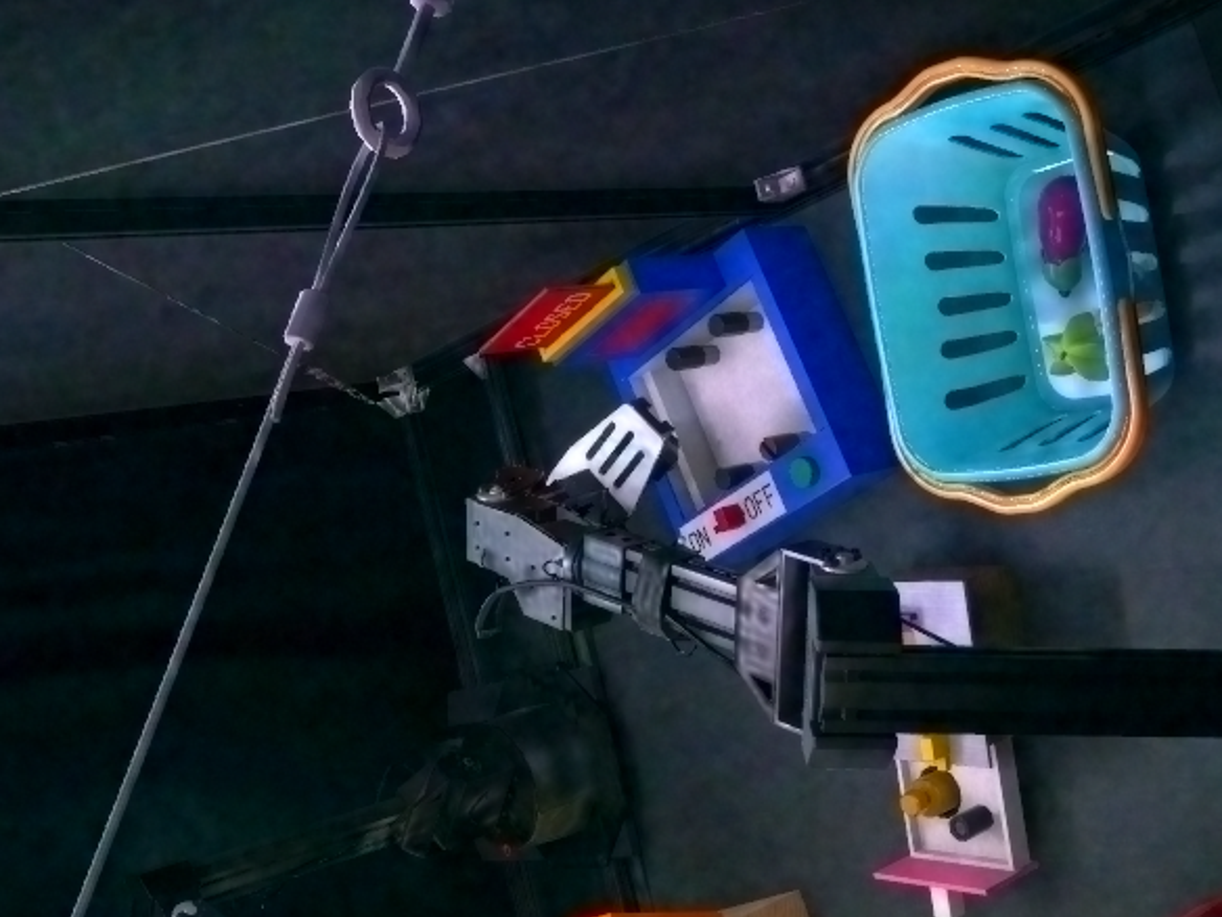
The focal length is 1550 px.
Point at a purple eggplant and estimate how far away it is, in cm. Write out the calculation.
Location: (1068, 239)
Endpoints: (1056, 178), (1069, 292)
Apparent size = √((1069 − 1056)² + (292 − 178)²) = 115 px
True size ≈ 7.9 cm
Distance = focal length × true size ÷ apparent size = 1550 × 7.9 ÷ 115 = 106.5 cm
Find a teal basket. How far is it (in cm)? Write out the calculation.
Location: (894, 245)
Endpoints: (976, 56), (1051, 506)
Apparent size = √((1051 − 976)² + (506 − 56)²) = 456 px
True size ≈ 28.7 cm
Distance = focal length × true size ÷ apparent size = 1550 × 28.7 ÷ 456 = 97.6 cm
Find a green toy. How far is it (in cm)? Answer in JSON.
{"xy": [1080, 336], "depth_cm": 105.7}
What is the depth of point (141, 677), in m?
1.454
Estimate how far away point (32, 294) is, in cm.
103.4
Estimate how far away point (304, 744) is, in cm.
156.3
